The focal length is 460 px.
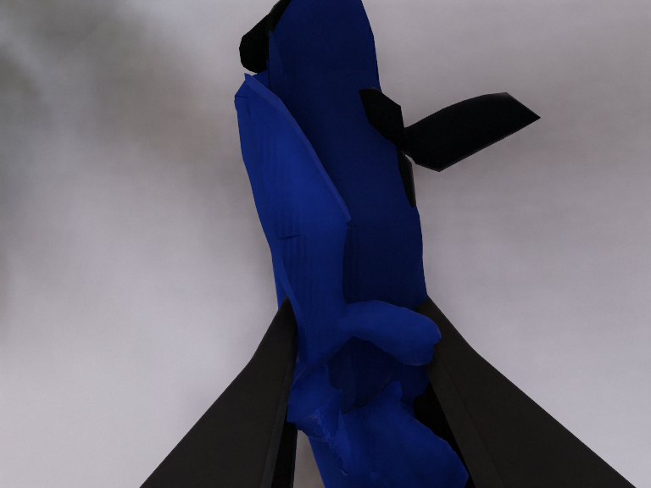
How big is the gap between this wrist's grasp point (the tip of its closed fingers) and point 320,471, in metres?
0.051

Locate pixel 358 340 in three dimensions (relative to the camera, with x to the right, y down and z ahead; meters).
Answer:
(0.007, 0.020, 0.096)

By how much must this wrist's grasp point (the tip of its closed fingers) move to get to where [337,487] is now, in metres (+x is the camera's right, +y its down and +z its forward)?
(-0.004, 0.053, 0.003)

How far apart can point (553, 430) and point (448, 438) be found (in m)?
0.041

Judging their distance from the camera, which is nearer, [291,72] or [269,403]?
[269,403]

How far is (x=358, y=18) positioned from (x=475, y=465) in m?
0.099

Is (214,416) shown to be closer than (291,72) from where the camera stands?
Yes

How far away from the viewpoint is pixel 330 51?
4.13 inches

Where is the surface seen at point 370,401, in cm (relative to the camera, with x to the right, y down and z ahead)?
(1.0, 3.4, 9.9)

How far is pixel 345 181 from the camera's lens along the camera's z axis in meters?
0.097

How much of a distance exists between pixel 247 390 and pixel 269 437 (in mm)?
13

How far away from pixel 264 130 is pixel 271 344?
0.045 metres

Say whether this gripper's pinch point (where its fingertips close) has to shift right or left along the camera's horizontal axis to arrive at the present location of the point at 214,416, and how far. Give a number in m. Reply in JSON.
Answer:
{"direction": "left", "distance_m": 0.026}

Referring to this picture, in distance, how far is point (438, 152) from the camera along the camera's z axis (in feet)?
0.366

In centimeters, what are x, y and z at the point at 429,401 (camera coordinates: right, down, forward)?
(2.5, 3.8, 10.9)

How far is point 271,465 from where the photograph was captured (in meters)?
0.073

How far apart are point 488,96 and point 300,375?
8.1cm

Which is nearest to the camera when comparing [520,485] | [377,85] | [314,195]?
[520,485]

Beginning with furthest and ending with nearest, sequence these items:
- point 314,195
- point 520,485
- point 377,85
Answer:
point 377,85
point 314,195
point 520,485

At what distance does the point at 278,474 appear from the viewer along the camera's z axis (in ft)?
0.343

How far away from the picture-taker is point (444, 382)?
0.085m

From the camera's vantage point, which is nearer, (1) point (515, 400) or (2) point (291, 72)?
(1) point (515, 400)

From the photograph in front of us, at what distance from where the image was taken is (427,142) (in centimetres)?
11.1

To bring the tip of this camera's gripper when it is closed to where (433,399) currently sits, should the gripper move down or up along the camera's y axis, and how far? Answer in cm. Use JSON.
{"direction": "down", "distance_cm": 2.2}

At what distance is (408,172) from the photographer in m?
0.109

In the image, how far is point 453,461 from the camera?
8.9 cm
